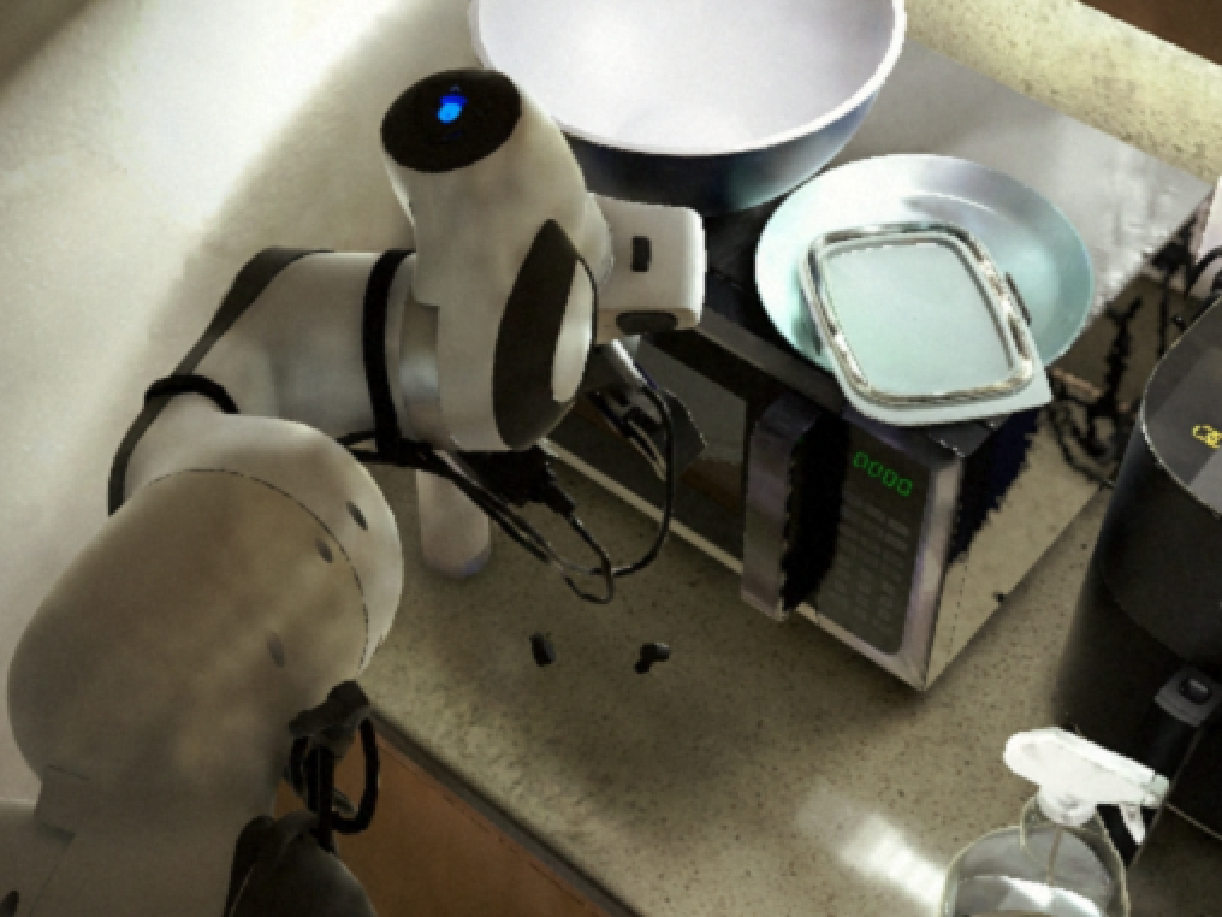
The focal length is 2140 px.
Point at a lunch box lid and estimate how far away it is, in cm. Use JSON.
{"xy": [956, 342], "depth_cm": 137.3}
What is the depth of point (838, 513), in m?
1.453
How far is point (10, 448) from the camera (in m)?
1.420
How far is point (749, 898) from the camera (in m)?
1.443
